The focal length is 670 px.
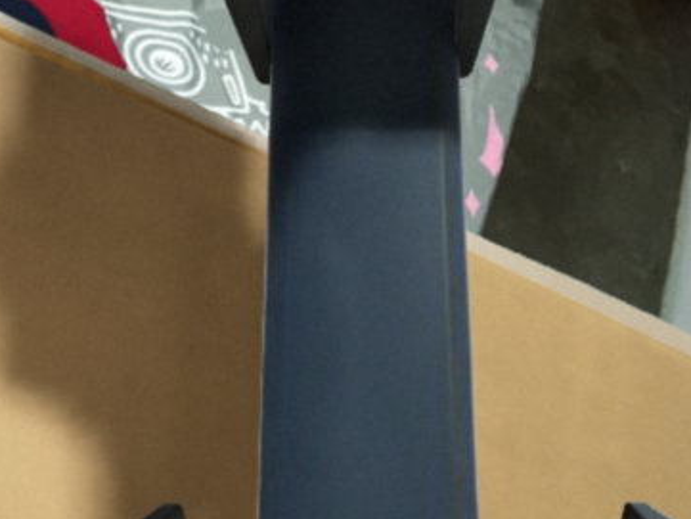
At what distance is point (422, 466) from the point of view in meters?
0.103

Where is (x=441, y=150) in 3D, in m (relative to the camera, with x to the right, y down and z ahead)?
(0.018, -0.017, 0.126)

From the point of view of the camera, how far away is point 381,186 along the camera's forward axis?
124 millimetres

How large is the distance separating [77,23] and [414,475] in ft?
2.231

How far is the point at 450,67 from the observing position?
134mm

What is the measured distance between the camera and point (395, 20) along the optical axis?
13.8cm

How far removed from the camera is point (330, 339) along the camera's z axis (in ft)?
0.372

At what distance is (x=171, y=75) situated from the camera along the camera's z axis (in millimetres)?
715

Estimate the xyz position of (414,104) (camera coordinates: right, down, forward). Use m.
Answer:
(0.013, -0.026, 0.131)

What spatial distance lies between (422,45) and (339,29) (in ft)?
0.052

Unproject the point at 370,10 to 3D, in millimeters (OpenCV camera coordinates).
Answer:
(5, -44, 139)

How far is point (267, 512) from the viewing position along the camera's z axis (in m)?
0.103

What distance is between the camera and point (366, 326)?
11.4 cm

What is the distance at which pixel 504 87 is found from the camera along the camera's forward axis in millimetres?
915
